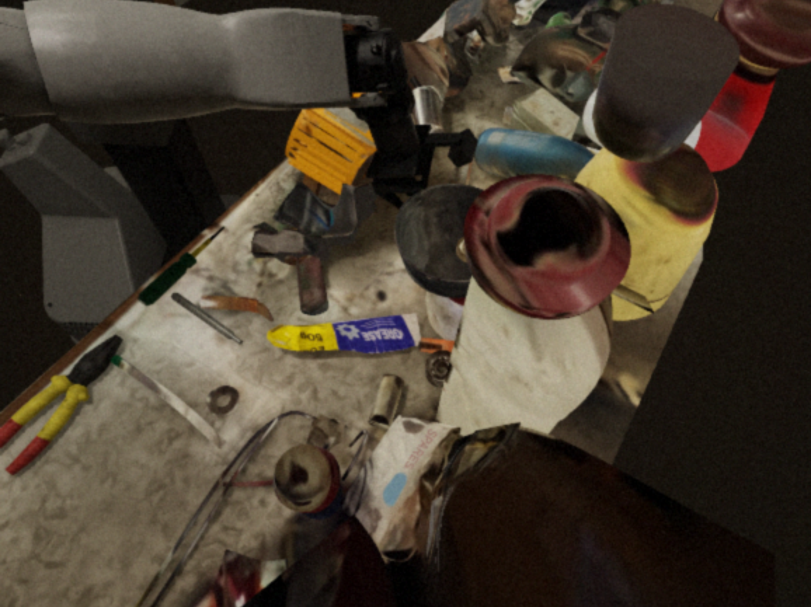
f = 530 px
To grasp the dark grey container at 639,70, the gripper must open about 11.6 centimeters.
The estimated width of the maroon rounded disc at 540,241 is 16.4 centimeters.
Of the two, the yellow handled pliers and the maroon rounded disc at 540,241, the one nearest the camera is the maroon rounded disc.
Measured from the camera, the white packet at 396,480 is 63.5 centimeters away.
The estimated distance from the yellow handled pliers at 87,373 to the dark grey container at 639,70 is 76.0 centimeters.
